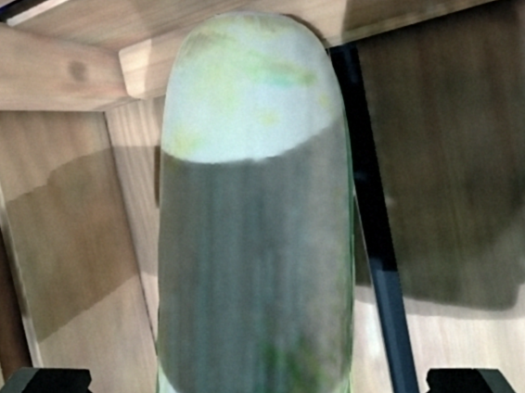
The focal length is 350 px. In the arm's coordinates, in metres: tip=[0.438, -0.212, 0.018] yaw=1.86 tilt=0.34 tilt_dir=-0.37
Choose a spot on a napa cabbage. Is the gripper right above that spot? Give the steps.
Napa cabbage: at (272, 341)
Spot straight below the gripper: (277, 302)
Gap right in the image ≈ 0.000 m
Gap up in the image ≈ -0.010 m
Image right, in the arm's axes = (cos(yaw), sin(yaw)) = (cos(1.86), sin(1.86)) = (-0.285, 0.958)
Image up, in the arm's axes = (-sin(yaw), cos(yaw)) = (-0.958, -0.285)
Move = gap right * image right + gap up * image up = 0.000 * (-0.285, 0.958) + (-0.010) * (-0.958, -0.285) = (0.010, 0.003) m
Goal = tip + move = (0.438, -0.212) + (0.010, 0.003) = (0.448, -0.209) m
Distance to move = sqrt(0.010^2 + 0.003^2) = 0.010 m
Lined up (within 0.02 m)? 0.010 < 0.02, so yes
